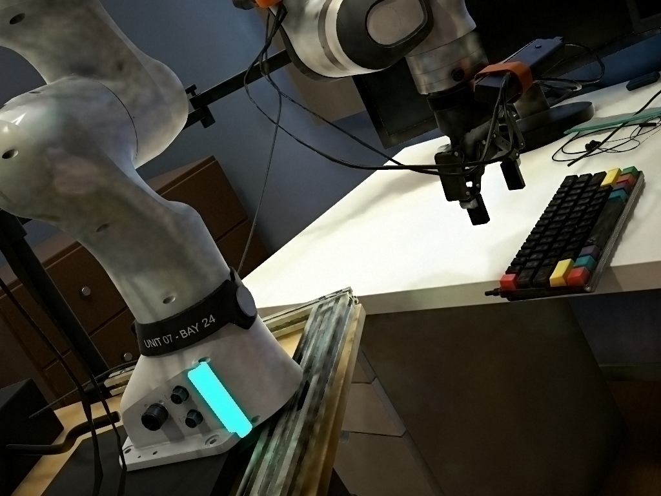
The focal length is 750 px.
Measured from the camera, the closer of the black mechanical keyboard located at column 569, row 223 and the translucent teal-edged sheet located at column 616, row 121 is the black mechanical keyboard.
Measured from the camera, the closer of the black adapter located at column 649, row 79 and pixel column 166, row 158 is the black adapter located at column 649, row 79.
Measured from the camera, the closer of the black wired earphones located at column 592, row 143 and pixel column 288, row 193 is the black wired earphones located at column 592, row 143.
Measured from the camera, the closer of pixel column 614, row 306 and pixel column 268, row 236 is pixel column 614, row 306.
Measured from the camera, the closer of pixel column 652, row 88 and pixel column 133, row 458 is pixel column 133, row 458.
